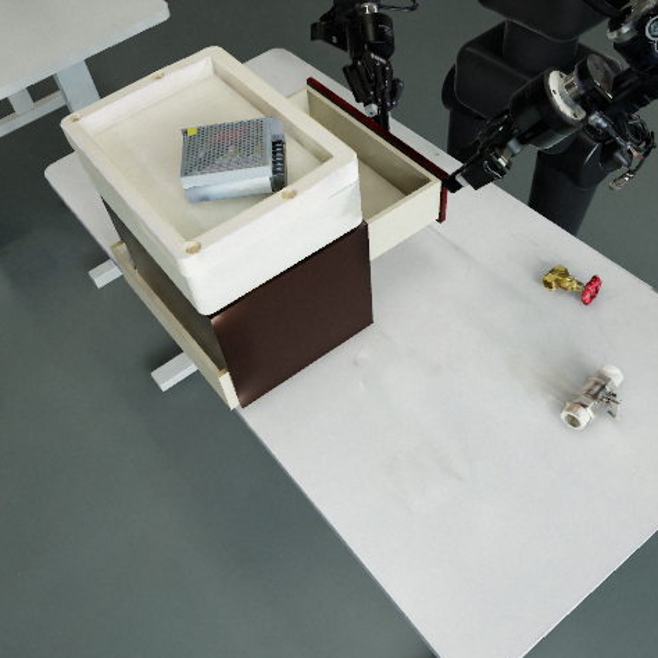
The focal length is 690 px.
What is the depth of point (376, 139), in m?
1.013
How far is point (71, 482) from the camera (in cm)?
179.4
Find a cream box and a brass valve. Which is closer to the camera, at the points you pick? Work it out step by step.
Cream box: pixel (233, 245), depth ≈ 76.9 cm
Brass valve: pixel (558, 276), depth ≈ 103.0 cm
Depths: 76.9 < 103.0
Closer to the camera: cream box
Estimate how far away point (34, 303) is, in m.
2.195
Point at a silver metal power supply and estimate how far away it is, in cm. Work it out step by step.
Location: (222, 165)
Edges: (180, 166), (285, 152)
Apparent size = √((285 − 180)² + (166 − 152)²) = 106 px
Actual size ≈ 13.1 cm
Depth = focal length × actual size / apparent size = 690 × 13.1 / 106 = 85.3 cm
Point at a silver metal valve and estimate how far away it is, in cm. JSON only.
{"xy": [574, 417], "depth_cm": 90.7}
